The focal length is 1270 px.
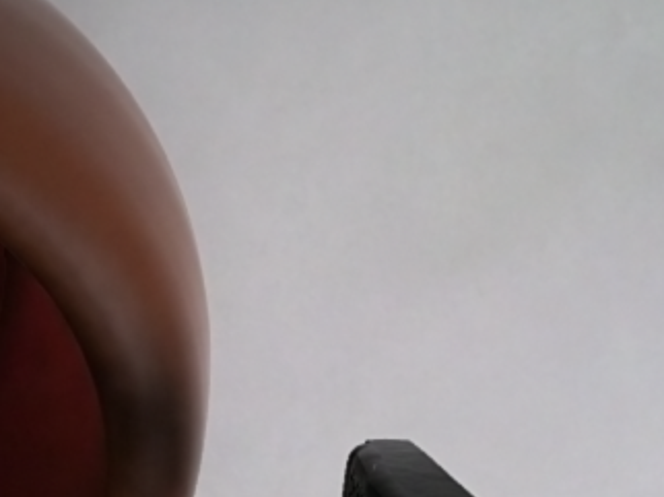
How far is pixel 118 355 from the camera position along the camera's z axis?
0.395 feet

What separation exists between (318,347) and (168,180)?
4.36 inches

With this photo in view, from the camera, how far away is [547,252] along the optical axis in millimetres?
255

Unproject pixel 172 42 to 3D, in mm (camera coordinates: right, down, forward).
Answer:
(-28, -35, 221)

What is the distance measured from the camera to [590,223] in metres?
0.256

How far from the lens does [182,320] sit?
12.8cm

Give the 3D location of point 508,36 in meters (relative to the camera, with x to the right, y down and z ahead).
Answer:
(0.031, -0.038, 0.238)

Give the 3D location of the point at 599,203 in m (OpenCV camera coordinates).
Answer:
(0.051, -0.008, 0.255)

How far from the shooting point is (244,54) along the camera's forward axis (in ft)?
0.738

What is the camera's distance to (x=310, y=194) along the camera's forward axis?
0.778ft

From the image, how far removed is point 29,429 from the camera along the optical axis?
164mm

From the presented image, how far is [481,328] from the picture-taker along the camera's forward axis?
257mm

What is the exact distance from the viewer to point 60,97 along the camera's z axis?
12.3 centimetres
